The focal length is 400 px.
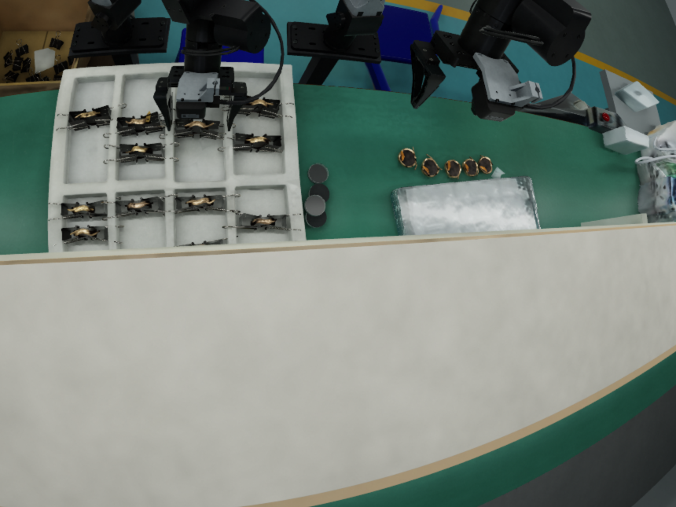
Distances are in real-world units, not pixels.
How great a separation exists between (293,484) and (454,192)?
0.630 meters

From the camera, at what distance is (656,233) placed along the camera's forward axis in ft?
2.403

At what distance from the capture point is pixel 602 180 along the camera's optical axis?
1.029 metres

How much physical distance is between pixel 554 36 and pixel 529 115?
28.72 inches

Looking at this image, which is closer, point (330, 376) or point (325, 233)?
point (330, 376)

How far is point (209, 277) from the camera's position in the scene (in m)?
0.430

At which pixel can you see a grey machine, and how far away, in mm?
[616,120], 1020 mm

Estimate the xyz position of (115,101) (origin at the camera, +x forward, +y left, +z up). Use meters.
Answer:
(0.583, 0.395, 0.263)

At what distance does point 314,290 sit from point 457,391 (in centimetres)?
25.7

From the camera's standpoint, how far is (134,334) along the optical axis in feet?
1.307

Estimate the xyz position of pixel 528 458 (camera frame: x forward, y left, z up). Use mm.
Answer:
(881, -506, -560)

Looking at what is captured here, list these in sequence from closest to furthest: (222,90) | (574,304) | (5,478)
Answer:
(5,478) → (222,90) → (574,304)

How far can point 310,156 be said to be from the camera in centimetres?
73.8

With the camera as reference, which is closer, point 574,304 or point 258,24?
point 258,24

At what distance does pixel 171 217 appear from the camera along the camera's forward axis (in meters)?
0.610

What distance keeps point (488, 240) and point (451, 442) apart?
0.998 ft

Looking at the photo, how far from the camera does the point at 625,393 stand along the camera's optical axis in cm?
103.6

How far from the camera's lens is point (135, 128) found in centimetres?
60.1
